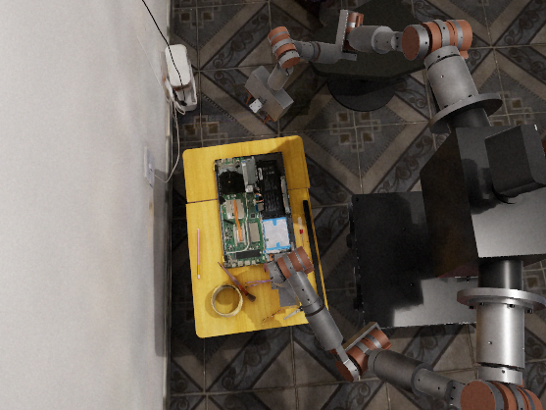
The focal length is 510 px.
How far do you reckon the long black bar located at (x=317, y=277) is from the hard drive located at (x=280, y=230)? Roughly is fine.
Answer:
approximately 18 centimeters
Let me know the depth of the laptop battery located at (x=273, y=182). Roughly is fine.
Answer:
approximately 162 centimeters
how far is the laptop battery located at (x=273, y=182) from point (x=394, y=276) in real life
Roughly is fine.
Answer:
approximately 54 centimeters
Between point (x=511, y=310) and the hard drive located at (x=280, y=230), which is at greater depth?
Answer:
the hard drive located at (x=280, y=230)
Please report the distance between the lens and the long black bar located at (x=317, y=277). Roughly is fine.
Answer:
approximately 154 centimeters
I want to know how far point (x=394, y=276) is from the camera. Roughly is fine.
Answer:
approximately 174 centimeters
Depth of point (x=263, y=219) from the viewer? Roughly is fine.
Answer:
approximately 160 centimeters
